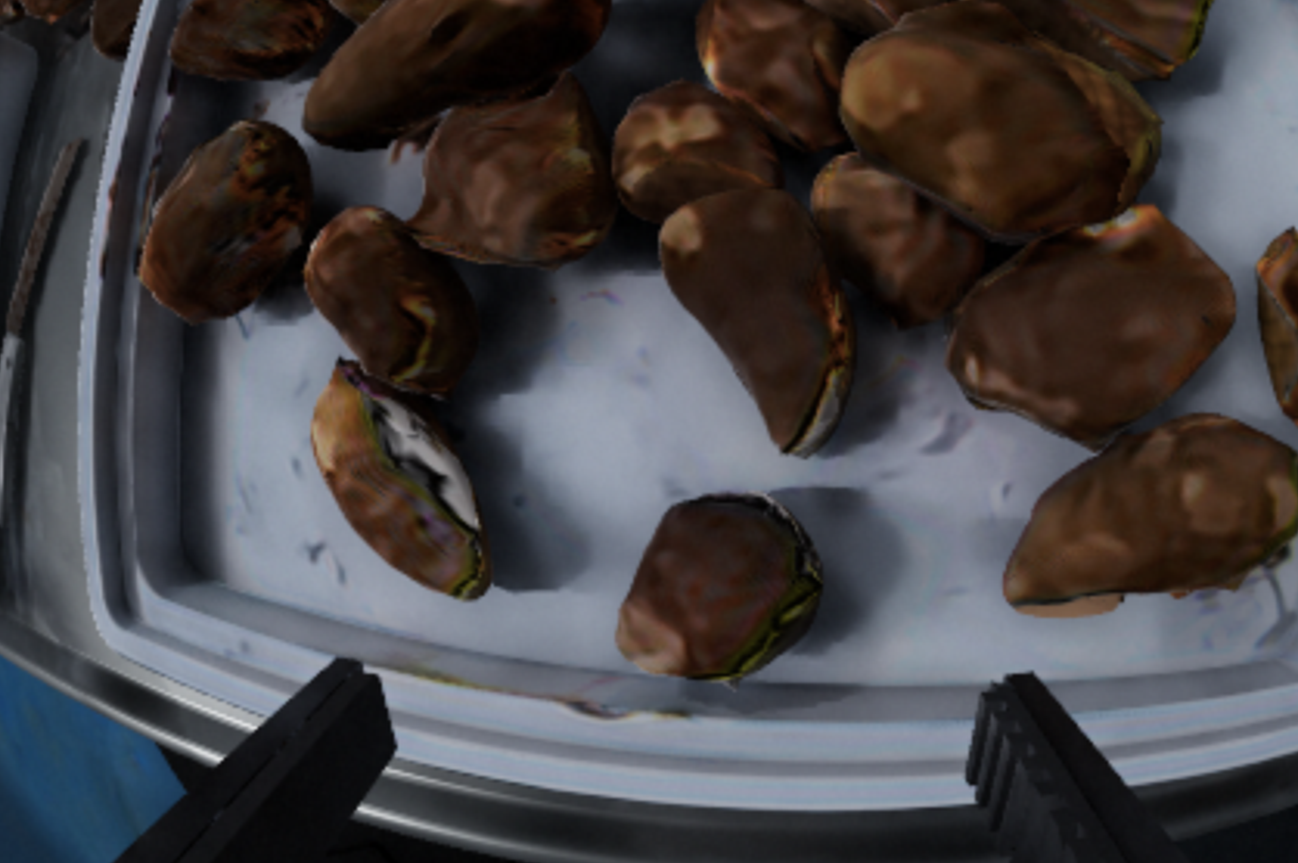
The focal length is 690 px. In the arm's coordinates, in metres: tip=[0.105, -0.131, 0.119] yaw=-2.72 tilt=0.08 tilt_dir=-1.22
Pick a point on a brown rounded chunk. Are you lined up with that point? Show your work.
Brown rounded chunk: at (749, 547)
Going straight down, the gripper lands at: (703, 532)
Gap right in the image ≈ 0.010 m
Gap up in the image ≈ -0.004 m
Image right, in the arm's axes = (cos(yaw), sin(yaw)) = (cos(-2.72), sin(-2.72)) = (-0.912, -0.409)
Image up, in the arm's axes = (-sin(yaw), cos(yaw)) = (0.409, -0.912)
Move = gap right * image right + gap up * image up = 0.010 * (-0.912, -0.409) + (-0.004) * (0.409, -0.912) = (-0.011, 0.000) m
Target = tip + move = (0.105, -0.131) + (-0.011, 0.000) = (0.094, -0.131) m
Distance to move = sqrt((-0.011)^2 + 0.000^2) = 0.011 m
Lined up (within 0.02 m)? 0.011 < 0.02, so yes
